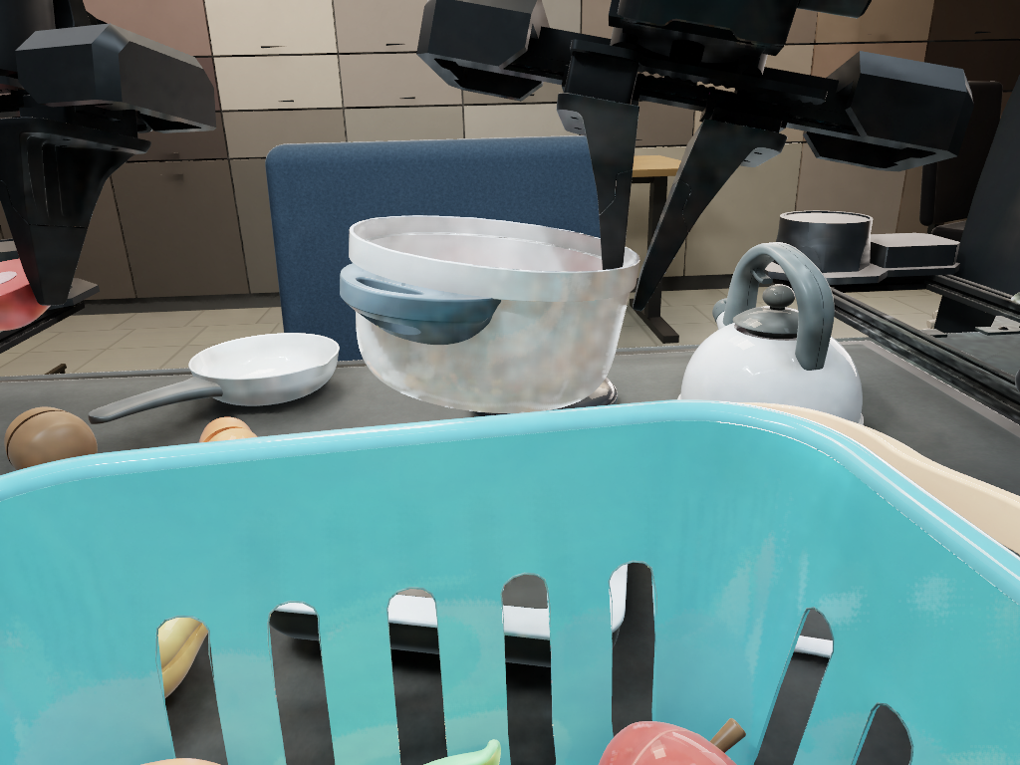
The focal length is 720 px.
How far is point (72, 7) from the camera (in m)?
0.307
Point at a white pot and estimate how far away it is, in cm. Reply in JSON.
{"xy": [416, 296], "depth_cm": 23.1}
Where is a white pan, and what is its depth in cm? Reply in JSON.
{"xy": [295, 368], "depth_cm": 63.0}
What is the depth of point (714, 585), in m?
0.216
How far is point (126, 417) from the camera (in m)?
0.549
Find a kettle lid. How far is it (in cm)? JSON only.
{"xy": [776, 315], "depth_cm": 48.2}
